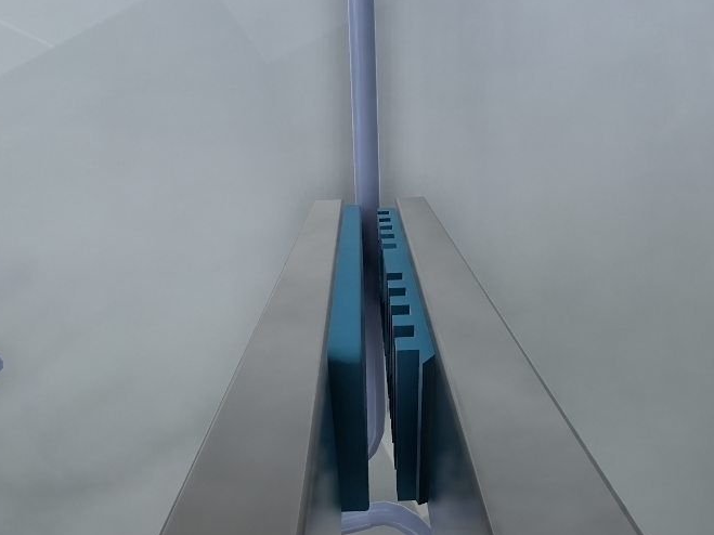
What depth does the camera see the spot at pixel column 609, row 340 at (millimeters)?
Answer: Somewhere near 109 millimeters.
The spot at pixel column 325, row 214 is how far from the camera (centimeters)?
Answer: The camera is 6.9 centimeters from the spot at pixel column 325, row 214.
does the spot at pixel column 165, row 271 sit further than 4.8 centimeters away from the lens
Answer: Yes.
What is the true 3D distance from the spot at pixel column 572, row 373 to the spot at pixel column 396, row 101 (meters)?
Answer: Roughly 0.085 meters.
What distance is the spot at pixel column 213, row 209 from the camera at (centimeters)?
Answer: The camera is 10.5 centimeters from the spot at pixel column 213, row 209.
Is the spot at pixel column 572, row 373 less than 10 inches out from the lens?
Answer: Yes.
